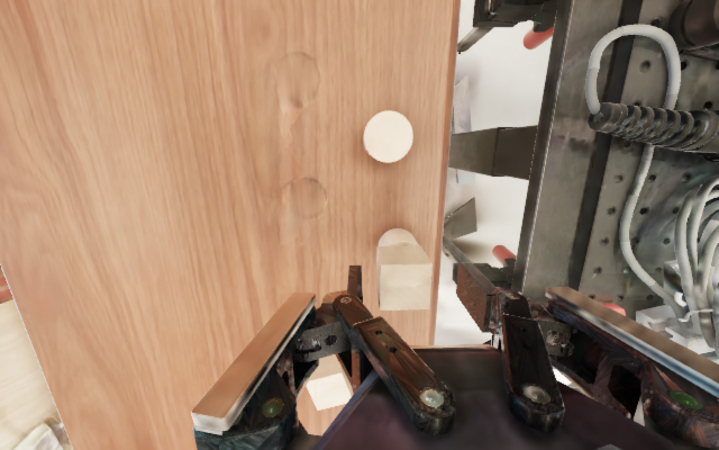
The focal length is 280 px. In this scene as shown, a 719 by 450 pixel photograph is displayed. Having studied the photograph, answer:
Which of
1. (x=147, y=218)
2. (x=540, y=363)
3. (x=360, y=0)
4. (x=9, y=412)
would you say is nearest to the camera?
(x=540, y=363)

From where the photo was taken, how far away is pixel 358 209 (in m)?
0.20

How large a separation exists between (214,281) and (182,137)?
0.11 meters

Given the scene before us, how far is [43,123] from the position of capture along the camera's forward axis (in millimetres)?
185

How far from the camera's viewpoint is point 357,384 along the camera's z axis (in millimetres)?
99

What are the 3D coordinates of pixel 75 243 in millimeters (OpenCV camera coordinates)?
(-215, 14, 208)

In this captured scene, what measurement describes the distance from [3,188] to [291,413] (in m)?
0.28

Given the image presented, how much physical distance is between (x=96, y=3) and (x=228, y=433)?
246mm

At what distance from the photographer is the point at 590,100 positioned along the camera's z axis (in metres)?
0.17

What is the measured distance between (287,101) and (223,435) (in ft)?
0.58

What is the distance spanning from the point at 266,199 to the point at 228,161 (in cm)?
3.6

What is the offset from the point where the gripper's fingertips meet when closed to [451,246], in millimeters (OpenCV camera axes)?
(102, 0, 228)

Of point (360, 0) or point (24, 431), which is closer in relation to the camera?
point (360, 0)

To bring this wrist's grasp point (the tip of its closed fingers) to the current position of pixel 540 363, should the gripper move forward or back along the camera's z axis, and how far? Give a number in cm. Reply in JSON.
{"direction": "back", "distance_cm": 9.3}

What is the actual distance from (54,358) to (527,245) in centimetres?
41.9

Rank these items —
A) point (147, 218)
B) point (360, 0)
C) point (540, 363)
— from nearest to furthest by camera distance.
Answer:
1. point (540, 363)
2. point (360, 0)
3. point (147, 218)

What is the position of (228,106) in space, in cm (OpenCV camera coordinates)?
(-8.7, -7.9, 18.3)

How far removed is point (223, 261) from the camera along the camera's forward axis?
21.3 centimetres

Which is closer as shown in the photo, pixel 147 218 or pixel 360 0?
pixel 360 0

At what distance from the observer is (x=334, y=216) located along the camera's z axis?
20.4 cm

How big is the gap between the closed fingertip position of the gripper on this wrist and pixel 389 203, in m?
0.06

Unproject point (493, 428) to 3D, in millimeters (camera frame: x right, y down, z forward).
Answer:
(32, 48, 65)

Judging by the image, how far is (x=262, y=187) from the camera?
0.20 m

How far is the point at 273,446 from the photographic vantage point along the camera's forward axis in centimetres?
6.6

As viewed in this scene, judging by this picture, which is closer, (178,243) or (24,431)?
(178,243)

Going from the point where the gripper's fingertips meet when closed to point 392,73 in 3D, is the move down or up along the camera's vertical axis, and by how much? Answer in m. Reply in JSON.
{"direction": "up", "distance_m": 0.129}

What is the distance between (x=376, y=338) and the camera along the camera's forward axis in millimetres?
88
